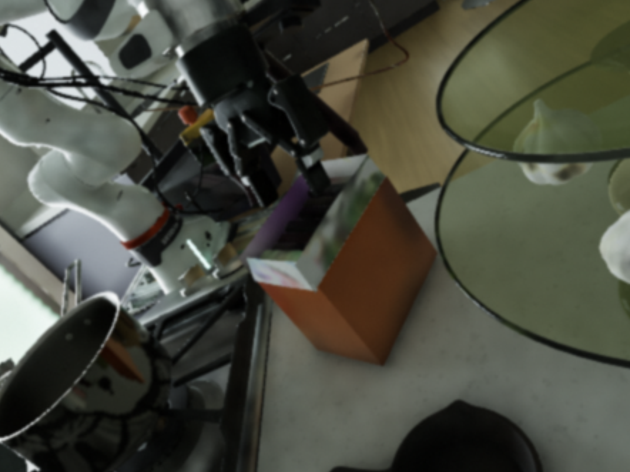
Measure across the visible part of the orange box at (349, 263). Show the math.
True span ≈ 15.6 cm
Endpoints: (288, 317), (409, 211)
Apparent span = sqrt((409 - 288)^2 + (317 - 211)^2) = 161 px
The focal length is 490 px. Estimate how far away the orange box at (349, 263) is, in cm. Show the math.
Depth = focal length * true span / apparent span = 490 * 15.6 / 161 = 47.5 cm
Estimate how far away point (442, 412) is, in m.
0.347
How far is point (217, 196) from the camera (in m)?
1.152
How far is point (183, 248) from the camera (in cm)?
102.0
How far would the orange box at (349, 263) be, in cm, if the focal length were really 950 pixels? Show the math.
Depth = focal length * true span / apparent span = 950 * 15.6 / 161 = 92.0 cm
